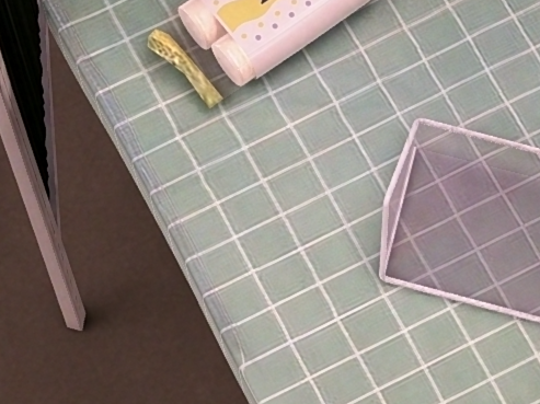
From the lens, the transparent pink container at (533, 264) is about 2.8 metres away.
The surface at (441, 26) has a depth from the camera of 2.9 metres.
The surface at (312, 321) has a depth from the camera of 2.8 metres.
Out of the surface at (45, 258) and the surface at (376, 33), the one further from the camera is the surface at (45, 258).
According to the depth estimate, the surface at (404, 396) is 2.7 metres from the camera.
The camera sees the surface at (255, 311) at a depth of 2.8 metres.
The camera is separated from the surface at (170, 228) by 2.8 metres.
